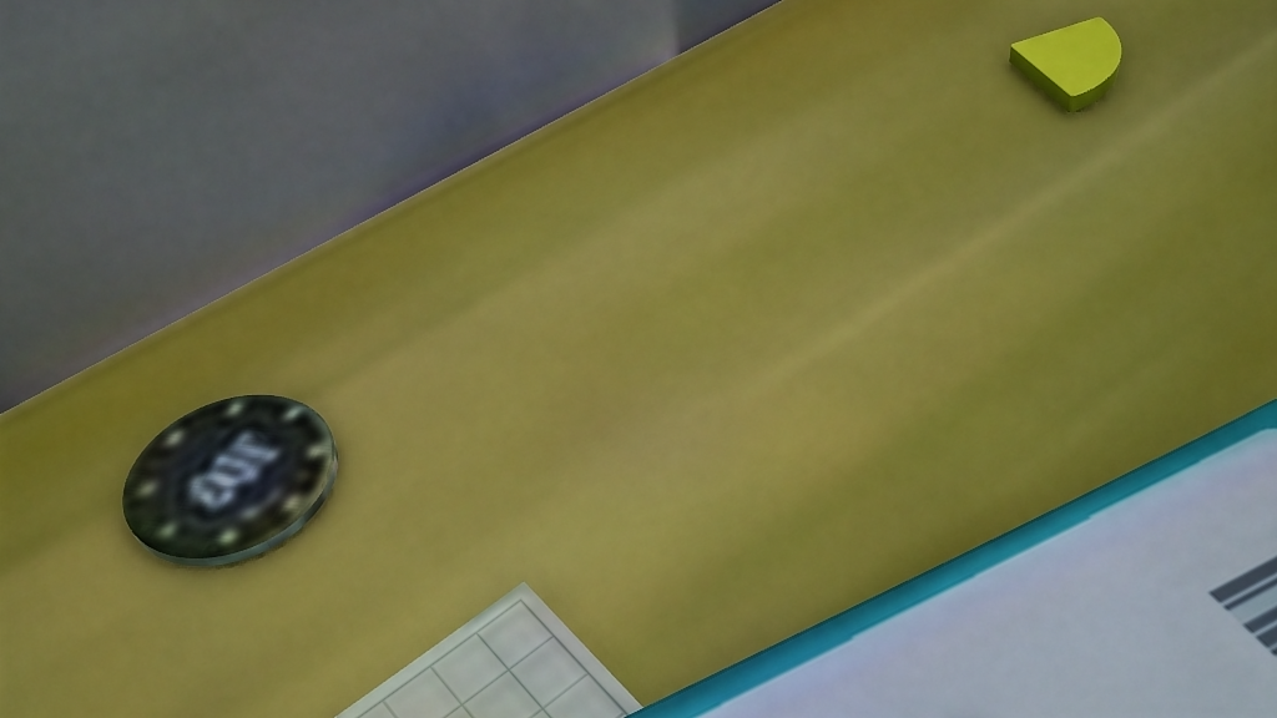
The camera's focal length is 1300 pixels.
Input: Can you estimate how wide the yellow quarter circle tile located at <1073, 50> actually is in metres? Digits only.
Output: 0.021
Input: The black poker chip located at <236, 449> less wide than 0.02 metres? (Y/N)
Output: N
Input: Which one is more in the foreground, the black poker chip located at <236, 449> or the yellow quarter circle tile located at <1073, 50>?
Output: black poker chip
